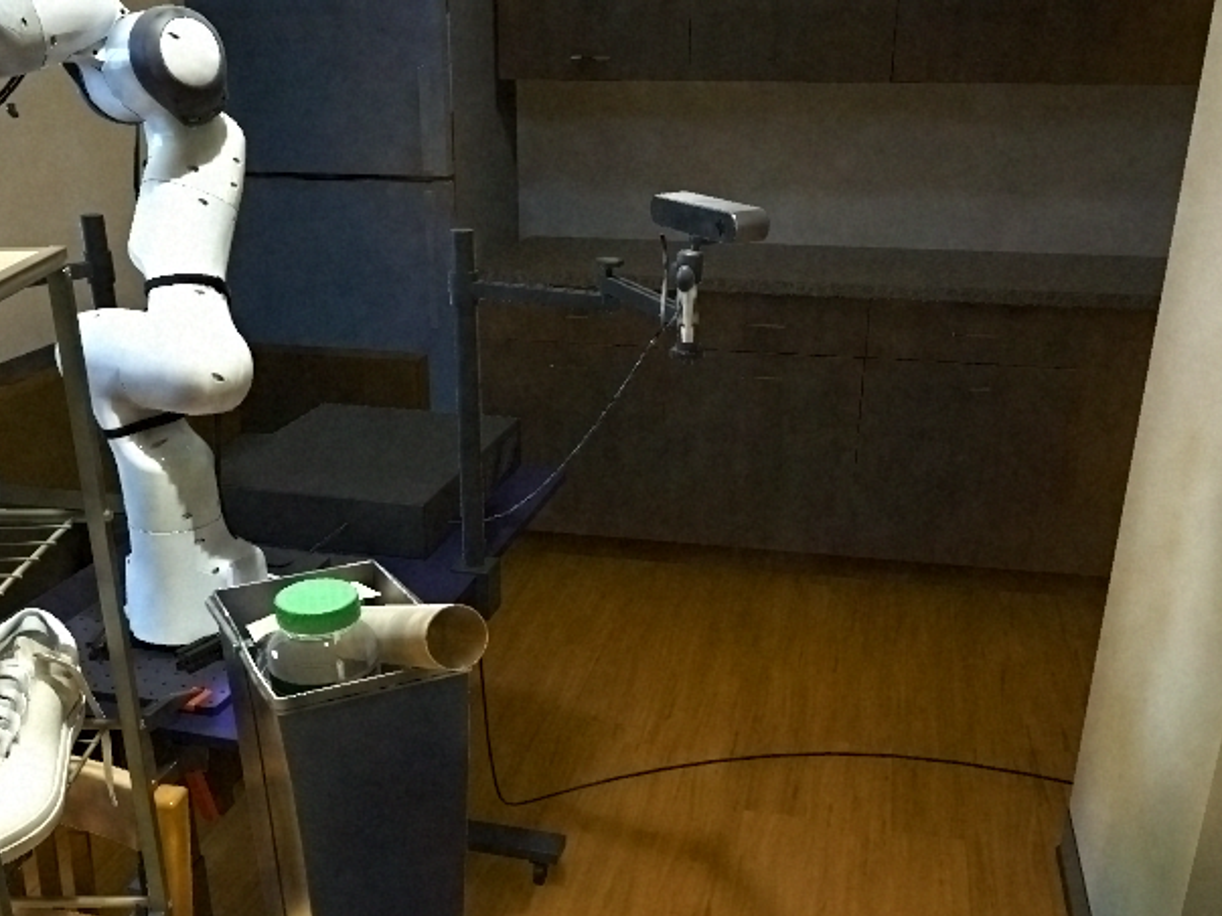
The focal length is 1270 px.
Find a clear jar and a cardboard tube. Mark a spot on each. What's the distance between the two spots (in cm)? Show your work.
Clear jar: at (327, 667), depth ≈ 88.6 cm
Cardboard tube: at (444, 633), depth ≈ 93.9 cm
Offset across the image ≈ 7.9 cm
Depth offset = 93.9 - 88.6 = 5.3 cm
Straight-line distance = √(offset across the image² + depth offset²) = √(7.9² + 5.3²) = 9.5 cm
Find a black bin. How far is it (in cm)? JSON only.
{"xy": [337, 846], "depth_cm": 93.7}
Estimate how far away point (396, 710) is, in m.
0.915
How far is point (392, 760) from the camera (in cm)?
92.8
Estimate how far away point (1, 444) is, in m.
2.634
